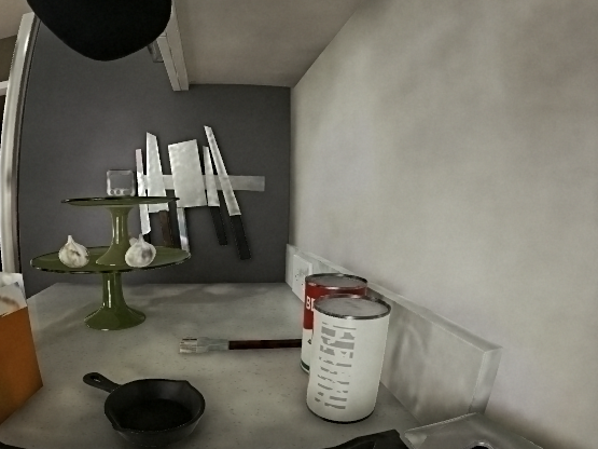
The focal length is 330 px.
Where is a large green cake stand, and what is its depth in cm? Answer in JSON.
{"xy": [116, 312], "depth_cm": 52.6}
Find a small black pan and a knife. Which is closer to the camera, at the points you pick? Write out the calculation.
Small black pan: pixel (143, 405), depth: about 29.7 cm
Knife: pixel (212, 193), depth: about 80.5 cm
Compare the depths: 29.7 < 80.5
Answer: small black pan
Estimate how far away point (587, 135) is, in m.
0.117
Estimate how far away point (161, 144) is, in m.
0.780
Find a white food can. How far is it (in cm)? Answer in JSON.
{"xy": [343, 331], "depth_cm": 26.9}
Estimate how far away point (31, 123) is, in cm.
71.7
